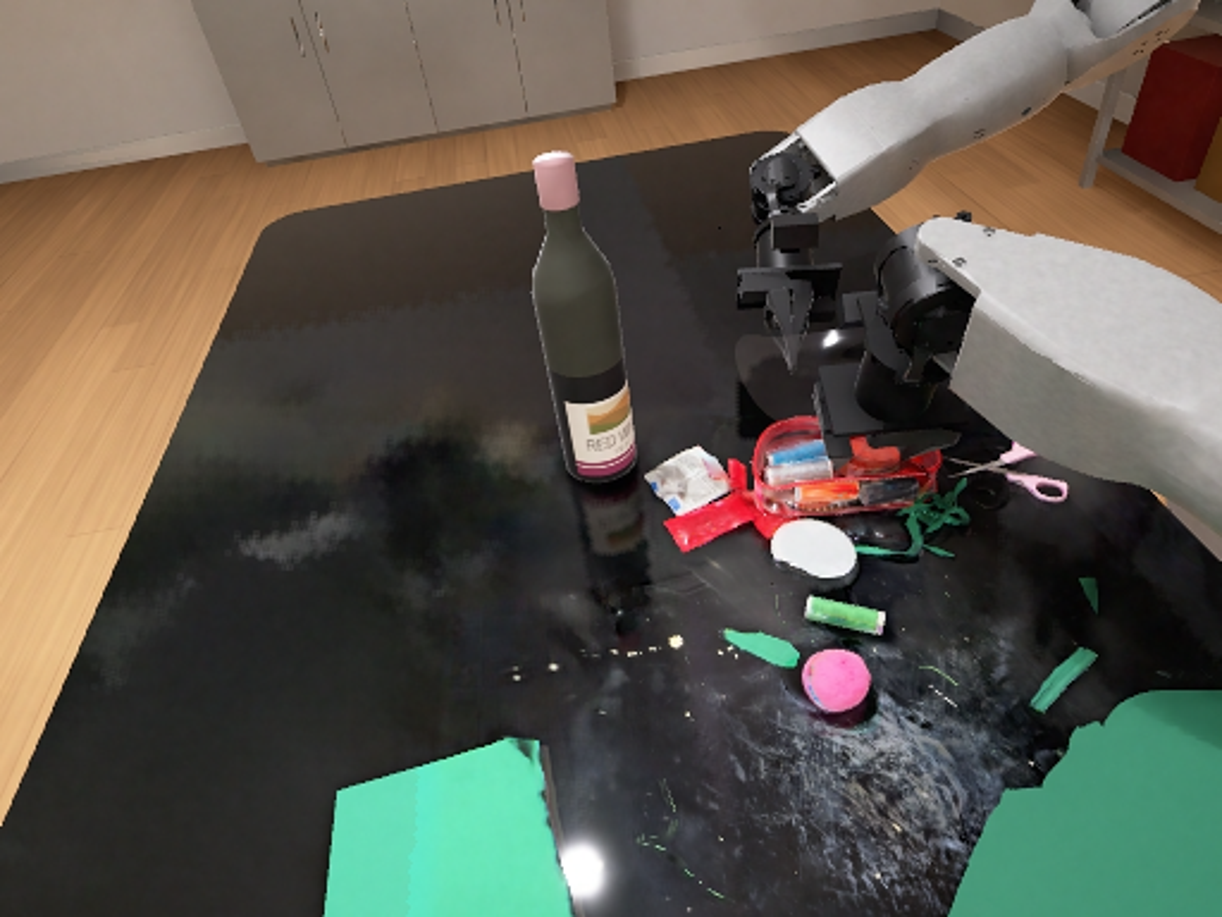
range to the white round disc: 655 millimetres.
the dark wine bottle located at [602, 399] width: 66 millimetres.
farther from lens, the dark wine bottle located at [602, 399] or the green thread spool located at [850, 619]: The dark wine bottle.
